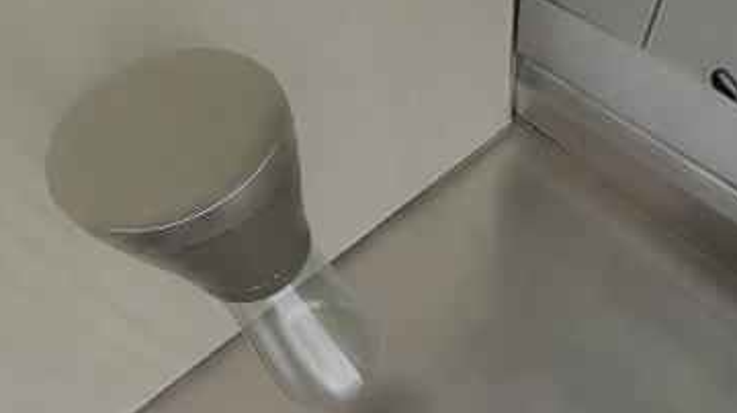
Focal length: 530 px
What's nearer the camera in this picture, the glass shaker seen at [332, 326] or the silver lid seen at [201, 158]?

The silver lid

How far is the point at [87, 119] from me, looking through this camera?

5.9 in

The point at [68, 205] is how far from the camera?

5.3 in

Checking: how far is the point at [218, 178] from my camera right now?

5.2 in

In this picture, how far from the camera is the point at [189, 230]?

5.1 in

How far is the point at [68, 205] located from the glass shaker seen at [332, 326]?

4.5 in

